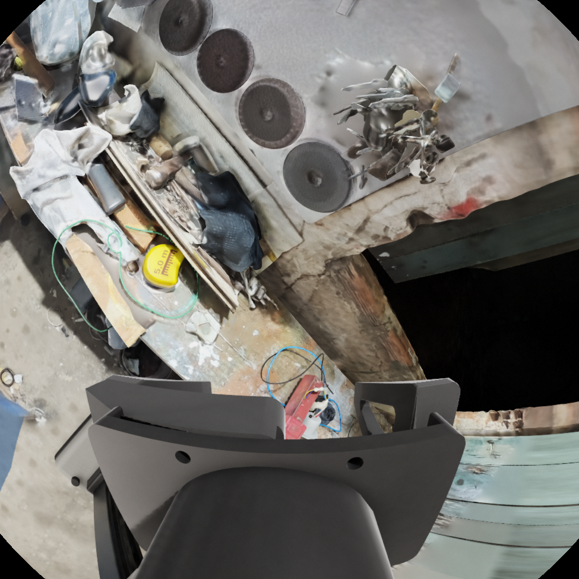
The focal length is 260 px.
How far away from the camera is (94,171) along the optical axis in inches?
13.24

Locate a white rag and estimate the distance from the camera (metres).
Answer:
[64,152], 0.293 metres

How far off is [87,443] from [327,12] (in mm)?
1434

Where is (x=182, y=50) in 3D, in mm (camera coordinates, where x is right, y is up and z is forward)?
(-178, 396, 278)

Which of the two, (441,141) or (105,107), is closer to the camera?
(441,141)

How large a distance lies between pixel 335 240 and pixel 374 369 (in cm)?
41.2

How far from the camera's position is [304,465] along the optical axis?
0.049m

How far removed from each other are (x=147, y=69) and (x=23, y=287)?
1.159m

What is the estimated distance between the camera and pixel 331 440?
54 millimetres

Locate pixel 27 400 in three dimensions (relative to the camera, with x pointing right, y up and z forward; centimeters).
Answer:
(-123.8, -52.2, 70.8)

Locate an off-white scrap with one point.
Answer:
(207, 321)

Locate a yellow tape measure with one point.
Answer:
(167,265)

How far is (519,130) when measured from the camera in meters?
0.189

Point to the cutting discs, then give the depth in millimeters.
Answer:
(193, 21), 233 millimeters

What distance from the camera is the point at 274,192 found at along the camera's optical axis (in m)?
0.466

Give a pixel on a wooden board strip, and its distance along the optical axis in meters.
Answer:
[97,272], 0.351 meters

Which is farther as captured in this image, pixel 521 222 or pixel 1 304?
pixel 1 304

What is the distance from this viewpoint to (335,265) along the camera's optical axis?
1.745 feet

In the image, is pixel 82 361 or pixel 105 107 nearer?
pixel 105 107

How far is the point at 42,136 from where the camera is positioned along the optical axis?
0.273 meters

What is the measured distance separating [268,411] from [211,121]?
53.5 centimetres

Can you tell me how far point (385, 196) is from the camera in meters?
0.357
